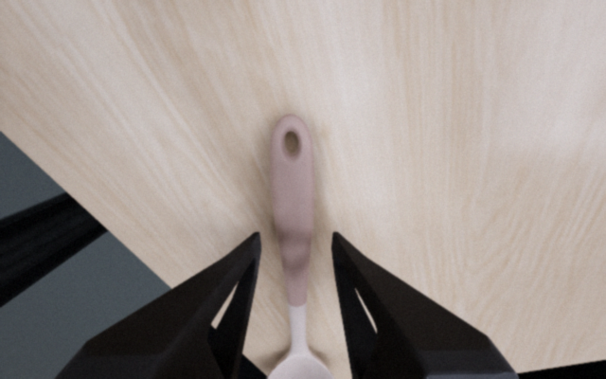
**What's the remaining forward stroke to the spot at pixel (34, 271)? Answer in a sentence.**
Along where the gripper points, the separation between its tips and the spot at pixel (34, 271) is 10.8cm.

**gap between jaw tips and the spot at pixel (12, 288)? Answer in a sentence.**
The spot at pixel (12, 288) is located 44.4cm from the end effector's fingertips.

**The spot at pixel (8, 296): still ahead of the fingertips after they advance 3cm in the direction they face? (yes/no)**
Yes.

**In this wrist-cam shot, is the spot at pixel (8, 296) right of the fingers? (yes/no)**
No.

